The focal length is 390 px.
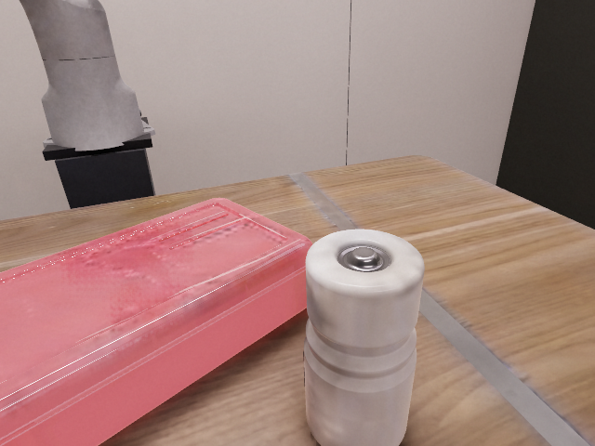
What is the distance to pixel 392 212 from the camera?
0.425 meters

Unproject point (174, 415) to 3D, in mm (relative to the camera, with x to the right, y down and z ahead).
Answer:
(-67, 105, 212)

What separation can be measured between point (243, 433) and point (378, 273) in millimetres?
120

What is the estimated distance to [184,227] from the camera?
0.289 meters

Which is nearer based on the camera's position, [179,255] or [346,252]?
[346,252]

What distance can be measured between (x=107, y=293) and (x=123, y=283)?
0.010 meters

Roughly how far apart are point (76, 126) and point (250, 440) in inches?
24.47

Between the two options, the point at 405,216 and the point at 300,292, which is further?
the point at 405,216

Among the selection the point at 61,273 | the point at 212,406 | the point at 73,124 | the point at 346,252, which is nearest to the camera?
the point at 346,252

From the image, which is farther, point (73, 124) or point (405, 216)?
point (73, 124)

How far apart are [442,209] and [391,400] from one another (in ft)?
0.987

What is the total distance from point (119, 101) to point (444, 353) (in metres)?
0.648

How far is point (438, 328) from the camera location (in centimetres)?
26.4

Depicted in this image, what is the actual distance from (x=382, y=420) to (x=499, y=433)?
0.073 m

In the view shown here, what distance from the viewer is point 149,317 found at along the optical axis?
0.198 metres

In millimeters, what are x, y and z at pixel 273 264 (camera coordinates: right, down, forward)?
(-15, 26, 241)

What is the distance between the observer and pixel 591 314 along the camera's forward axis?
0.890ft

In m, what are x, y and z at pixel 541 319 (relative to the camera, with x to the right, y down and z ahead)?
(0.169, 0.067, 0.269)

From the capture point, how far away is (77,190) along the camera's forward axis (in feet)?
2.202

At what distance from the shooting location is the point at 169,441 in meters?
0.198

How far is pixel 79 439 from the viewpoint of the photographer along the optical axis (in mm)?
183

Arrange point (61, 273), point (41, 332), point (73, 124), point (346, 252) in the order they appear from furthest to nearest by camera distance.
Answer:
point (73, 124)
point (61, 273)
point (41, 332)
point (346, 252)

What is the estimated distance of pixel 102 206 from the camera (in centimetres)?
46.4
